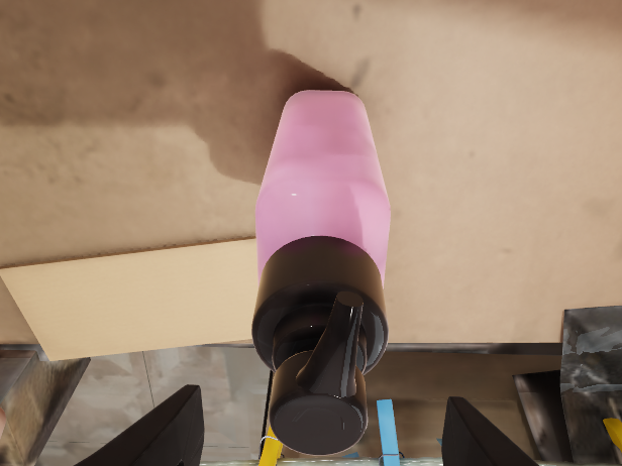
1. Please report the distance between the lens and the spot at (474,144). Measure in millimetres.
253mm.
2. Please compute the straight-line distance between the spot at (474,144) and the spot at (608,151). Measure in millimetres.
62mm.
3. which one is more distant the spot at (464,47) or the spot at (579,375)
The spot at (579,375).
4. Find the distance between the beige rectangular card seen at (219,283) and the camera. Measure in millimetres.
293mm.
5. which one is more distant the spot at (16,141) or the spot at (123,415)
The spot at (123,415).
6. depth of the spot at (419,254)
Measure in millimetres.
284mm.
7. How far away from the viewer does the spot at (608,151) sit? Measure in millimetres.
252mm.
